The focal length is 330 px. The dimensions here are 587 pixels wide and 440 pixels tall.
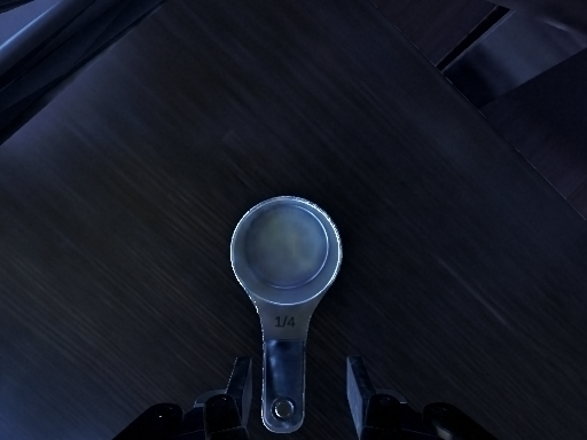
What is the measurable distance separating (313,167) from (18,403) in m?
0.23

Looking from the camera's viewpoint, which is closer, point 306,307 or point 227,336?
point 306,307

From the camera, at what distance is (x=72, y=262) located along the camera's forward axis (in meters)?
0.20

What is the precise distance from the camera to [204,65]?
0.653 feet

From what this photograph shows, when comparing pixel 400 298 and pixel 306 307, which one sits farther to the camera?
pixel 400 298

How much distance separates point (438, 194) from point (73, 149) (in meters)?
0.23

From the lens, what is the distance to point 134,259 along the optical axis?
7.94 inches

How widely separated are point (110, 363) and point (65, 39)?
0.681ft

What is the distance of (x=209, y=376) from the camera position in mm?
206

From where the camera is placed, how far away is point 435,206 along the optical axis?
20.7cm

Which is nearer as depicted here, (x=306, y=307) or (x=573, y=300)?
(x=306, y=307)

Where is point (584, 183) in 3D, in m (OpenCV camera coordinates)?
(0.876, -0.109, 0.991)

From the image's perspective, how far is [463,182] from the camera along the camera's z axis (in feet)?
0.68

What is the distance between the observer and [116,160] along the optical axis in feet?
0.65

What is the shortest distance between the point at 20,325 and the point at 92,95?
147 mm

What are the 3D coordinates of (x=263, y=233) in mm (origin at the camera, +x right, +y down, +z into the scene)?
(-19, 8, 202)

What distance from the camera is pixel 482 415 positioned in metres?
0.21
